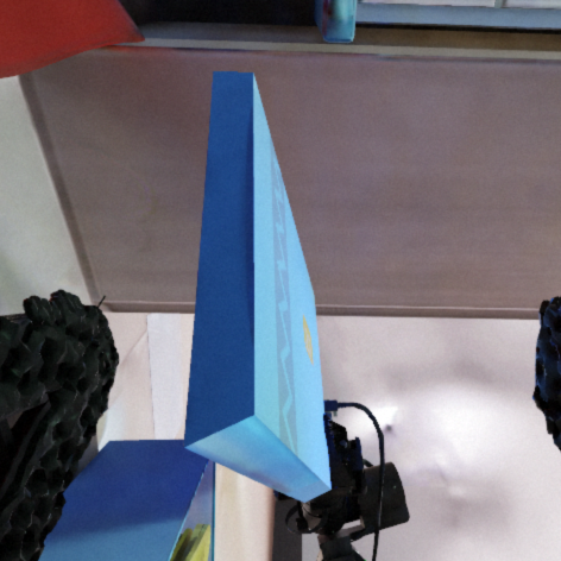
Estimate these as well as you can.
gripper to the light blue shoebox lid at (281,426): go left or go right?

Left

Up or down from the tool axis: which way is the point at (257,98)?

Up

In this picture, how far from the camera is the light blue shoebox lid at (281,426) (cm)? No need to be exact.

21 centimeters

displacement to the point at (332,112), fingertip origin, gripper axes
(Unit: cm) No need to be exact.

Right by 2 centimeters / up by 3 centimeters / forward by 43 centimeters

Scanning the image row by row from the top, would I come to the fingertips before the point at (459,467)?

Yes

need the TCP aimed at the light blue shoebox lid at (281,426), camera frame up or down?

Down

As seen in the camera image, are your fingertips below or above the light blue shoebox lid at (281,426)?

Above

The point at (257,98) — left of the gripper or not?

Yes

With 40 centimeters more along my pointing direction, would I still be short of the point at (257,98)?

No

